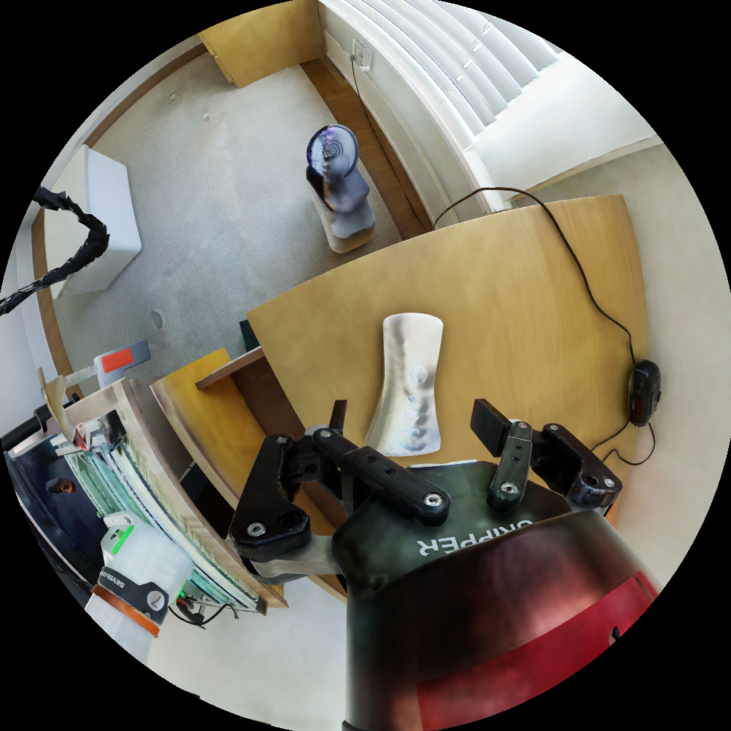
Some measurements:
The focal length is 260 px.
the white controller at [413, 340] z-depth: 7.0 inches
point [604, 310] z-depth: 7.9 inches
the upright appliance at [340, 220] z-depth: 26.7 inches
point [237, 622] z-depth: 21.4 inches
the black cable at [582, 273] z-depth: 7.2 inches
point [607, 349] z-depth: 8.4 inches
